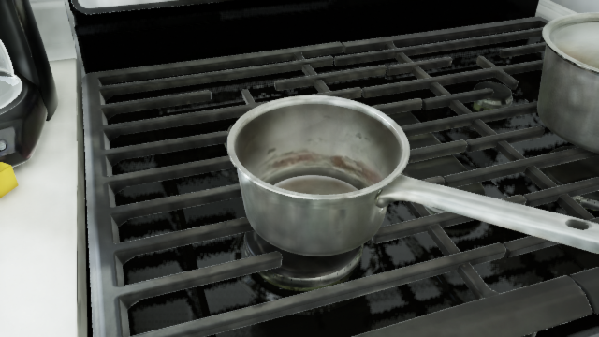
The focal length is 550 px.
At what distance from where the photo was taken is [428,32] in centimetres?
86.9

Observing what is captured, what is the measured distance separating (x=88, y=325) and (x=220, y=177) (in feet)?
0.71

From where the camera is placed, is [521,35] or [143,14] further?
[521,35]

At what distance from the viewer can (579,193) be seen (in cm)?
55.2

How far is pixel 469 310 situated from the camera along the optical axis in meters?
0.42

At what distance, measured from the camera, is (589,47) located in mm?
580

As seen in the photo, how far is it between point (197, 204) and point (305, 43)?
408 mm

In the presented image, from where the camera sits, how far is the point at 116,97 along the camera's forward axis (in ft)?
2.50

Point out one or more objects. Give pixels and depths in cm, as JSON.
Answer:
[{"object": "silver pot", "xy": [309, 188], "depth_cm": 53.5}, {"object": "grate", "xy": [533, 304], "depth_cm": 42.5}]

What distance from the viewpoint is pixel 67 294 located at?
47.2 cm

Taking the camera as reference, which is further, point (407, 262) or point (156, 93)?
point (156, 93)

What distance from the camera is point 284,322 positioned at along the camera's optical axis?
1.594 feet

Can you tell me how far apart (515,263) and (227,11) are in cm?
50.6

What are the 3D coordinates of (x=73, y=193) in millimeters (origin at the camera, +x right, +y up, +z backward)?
(-242, -27, -585)

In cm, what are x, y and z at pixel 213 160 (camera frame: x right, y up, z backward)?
(-9.0, 0.8, -57.4)

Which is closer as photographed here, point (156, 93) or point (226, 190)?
point (226, 190)

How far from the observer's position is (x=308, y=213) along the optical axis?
42.0cm

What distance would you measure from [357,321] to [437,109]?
1.358ft
